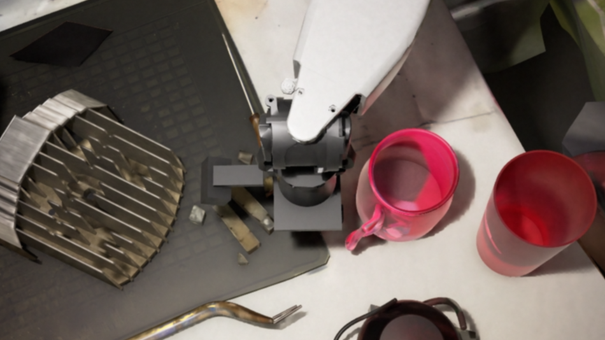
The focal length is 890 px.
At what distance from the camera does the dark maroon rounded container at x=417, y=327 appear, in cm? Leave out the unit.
88.1

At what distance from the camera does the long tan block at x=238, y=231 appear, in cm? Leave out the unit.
97.1

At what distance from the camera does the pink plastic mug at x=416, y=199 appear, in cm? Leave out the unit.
100.1

